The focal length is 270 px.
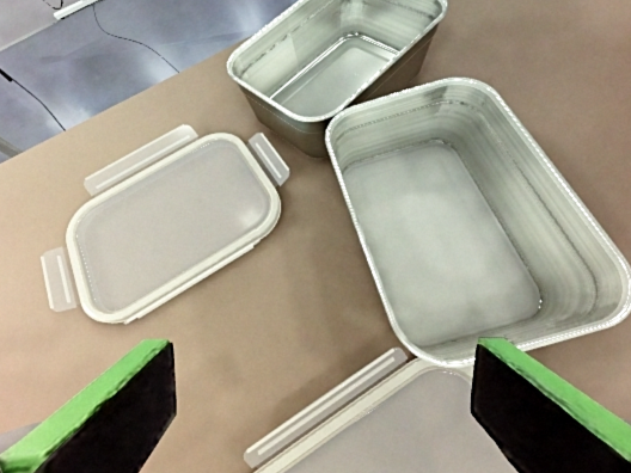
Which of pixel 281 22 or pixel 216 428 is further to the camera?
pixel 281 22

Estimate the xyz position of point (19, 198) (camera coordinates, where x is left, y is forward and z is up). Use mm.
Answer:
(323, 292, 41)

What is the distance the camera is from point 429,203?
0.767 ft

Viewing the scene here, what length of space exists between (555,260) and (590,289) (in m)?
0.026

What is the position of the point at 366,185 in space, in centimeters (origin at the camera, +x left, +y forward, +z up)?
(-4.6, 24.8, 4.6)

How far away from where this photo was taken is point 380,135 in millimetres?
237

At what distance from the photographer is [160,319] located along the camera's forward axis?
0.221 m

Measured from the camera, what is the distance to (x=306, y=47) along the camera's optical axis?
304 millimetres

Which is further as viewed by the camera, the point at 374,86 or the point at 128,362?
the point at 374,86

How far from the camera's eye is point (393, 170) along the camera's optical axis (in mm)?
251

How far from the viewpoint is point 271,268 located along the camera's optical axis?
228 mm

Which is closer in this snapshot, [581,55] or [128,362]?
[128,362]

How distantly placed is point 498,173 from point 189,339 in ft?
0.897

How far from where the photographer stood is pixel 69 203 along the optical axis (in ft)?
0.923

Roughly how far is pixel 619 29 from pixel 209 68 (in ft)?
1.466

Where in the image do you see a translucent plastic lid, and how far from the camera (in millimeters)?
(203, 223), 242 millimeters

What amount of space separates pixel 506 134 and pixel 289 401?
0.799 ft

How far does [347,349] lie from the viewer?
0.197m
